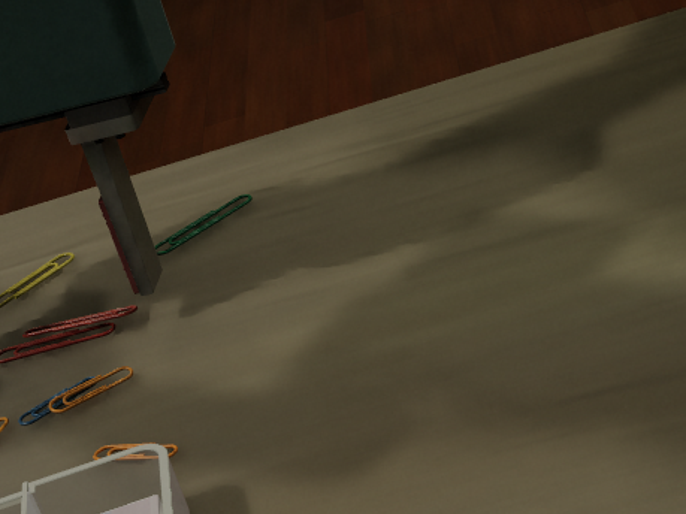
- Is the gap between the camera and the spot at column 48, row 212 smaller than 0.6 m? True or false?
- False.
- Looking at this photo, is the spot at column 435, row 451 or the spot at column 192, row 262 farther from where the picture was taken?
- The spot at column 192, row 262.
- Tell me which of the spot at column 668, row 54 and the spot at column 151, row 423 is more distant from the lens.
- The spot at column 668, row 54.
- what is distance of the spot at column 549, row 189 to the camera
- Roughly 0.755 m.
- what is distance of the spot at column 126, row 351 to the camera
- Roughly 0.745 m.
